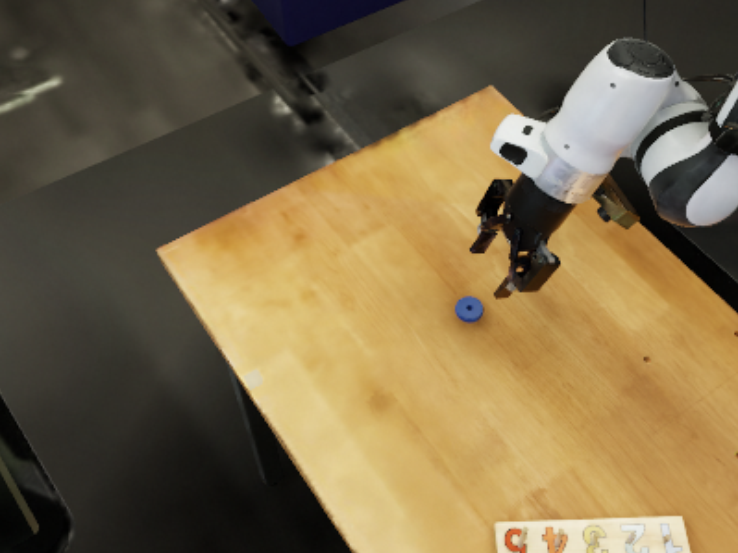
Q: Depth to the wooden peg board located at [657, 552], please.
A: 98 cm
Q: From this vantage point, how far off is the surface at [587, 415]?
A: 109 cm
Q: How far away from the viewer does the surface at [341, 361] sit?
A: 114 cm
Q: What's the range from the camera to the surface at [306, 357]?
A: 114 cm
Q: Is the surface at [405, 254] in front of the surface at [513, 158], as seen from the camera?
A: no
